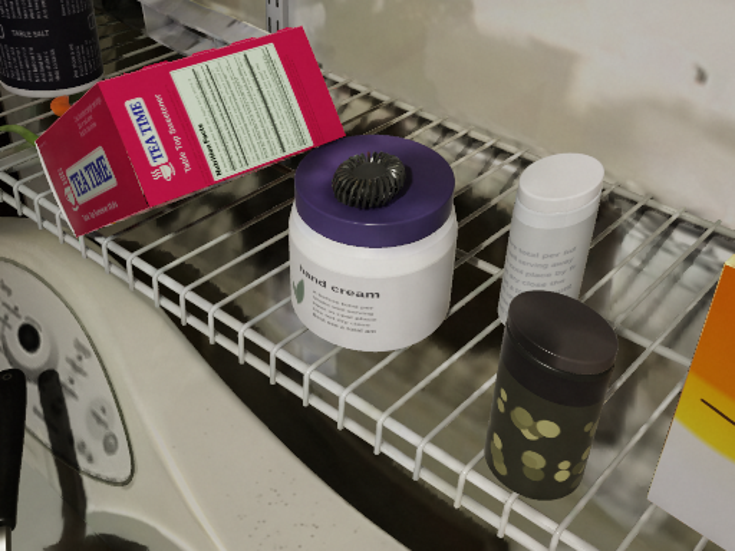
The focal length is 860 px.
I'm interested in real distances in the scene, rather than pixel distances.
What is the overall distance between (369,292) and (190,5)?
1.501 ft

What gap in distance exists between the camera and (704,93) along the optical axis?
578mm

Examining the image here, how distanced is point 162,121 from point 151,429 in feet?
1.10

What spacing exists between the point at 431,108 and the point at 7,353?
0.45m

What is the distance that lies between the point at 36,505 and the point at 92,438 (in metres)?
0.09

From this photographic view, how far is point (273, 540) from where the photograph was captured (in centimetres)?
65.0

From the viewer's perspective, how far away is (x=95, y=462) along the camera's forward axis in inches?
28.53

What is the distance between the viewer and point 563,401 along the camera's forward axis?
352mm

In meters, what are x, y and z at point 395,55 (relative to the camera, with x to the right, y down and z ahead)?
(0.024, -0.188, 0.737)

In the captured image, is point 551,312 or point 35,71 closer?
point 551,312

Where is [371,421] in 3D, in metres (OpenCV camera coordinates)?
(0.004, 0.171, 1.015)

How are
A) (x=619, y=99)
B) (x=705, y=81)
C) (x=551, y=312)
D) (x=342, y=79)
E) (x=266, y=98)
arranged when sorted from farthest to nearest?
1. (x=342, y=79)
2. (x=619, y=99)
3. (x=705, y=81)
4. (x=266, y=98)
5. (x=551, y=312)

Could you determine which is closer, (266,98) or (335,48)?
(266,98)

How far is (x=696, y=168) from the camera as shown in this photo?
60.6 cm

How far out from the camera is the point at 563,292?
461 millimetres

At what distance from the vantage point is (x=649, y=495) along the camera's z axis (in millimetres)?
392

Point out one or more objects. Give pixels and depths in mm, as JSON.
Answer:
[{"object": "small white canister", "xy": [536, 264], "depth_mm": 451}, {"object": "pink box", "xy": [96, 184], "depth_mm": 471}, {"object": "white jar", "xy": [386, 292], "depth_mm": 440}, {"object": "dark scrubber", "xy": [361, 170], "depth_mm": 429}, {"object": "small black can", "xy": [531, 452], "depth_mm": 374}]

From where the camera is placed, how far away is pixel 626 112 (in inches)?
24.46
